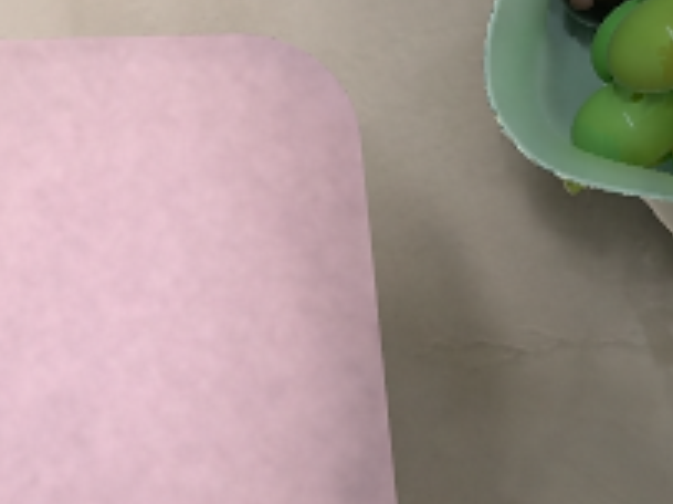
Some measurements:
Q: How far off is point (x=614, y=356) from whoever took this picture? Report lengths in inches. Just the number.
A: 8.8
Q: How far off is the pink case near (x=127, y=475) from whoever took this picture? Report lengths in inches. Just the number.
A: 2.7
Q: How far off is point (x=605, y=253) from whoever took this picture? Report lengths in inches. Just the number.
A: 9.1
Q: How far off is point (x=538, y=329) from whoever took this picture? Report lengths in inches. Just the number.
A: 8.6
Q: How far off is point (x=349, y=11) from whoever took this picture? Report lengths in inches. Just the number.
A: 9.0
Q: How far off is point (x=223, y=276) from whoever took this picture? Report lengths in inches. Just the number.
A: 3.2
